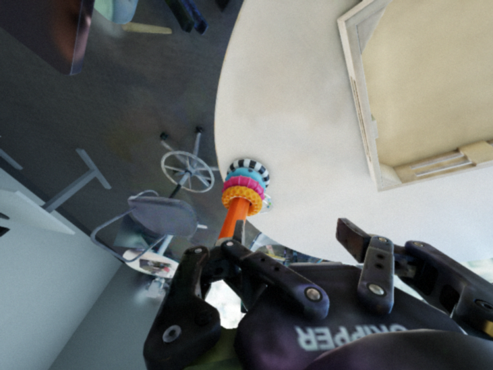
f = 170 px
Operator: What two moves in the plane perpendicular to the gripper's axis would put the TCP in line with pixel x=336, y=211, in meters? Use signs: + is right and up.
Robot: [+0.205, -0.109]
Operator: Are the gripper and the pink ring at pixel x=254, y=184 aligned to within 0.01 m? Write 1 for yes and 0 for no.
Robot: 0
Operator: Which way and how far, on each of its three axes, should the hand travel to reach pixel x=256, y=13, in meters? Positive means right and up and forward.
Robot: [-0.026, +0.239, +0.126]
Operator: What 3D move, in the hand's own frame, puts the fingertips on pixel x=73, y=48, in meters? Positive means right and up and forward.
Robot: [-0.307, +0.216, +0.173]
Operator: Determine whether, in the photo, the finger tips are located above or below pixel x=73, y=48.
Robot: below
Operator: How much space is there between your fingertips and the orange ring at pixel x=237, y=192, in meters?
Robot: 0.180
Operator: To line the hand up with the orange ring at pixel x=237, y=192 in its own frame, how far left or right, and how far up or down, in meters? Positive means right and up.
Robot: [-0.063, -0.016]
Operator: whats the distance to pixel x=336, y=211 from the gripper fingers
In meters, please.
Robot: 0.366
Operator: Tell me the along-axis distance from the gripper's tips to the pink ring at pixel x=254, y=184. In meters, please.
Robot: 0.187
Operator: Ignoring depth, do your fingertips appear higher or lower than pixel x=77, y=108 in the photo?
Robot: lower
